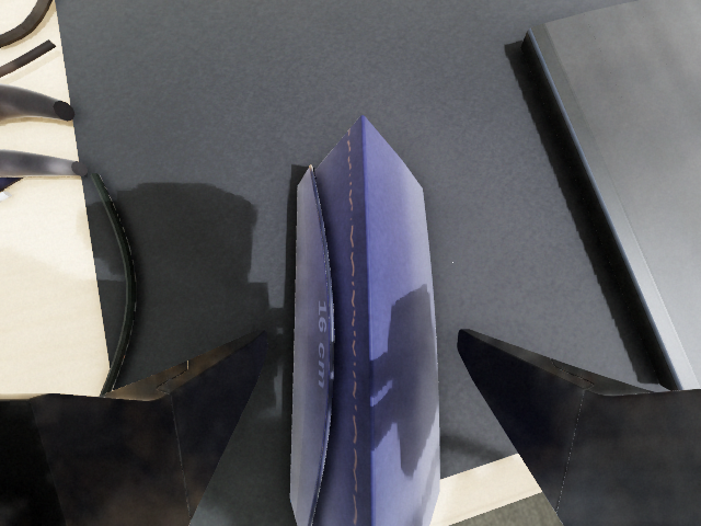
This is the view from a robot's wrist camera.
what is distance of the spot at pixel (100, 190) to the camera
That's 12.8 cm.
How much larger is the depth of the curved dark cable located at (126, 247) than that of the spot at pixel (115, 444)?
8.4 cm behind.
Tell me how far into the scene the spot at pixel (312, 50) sits, measured from the camera.
Roughly 14.8 cm from the viewpoint.
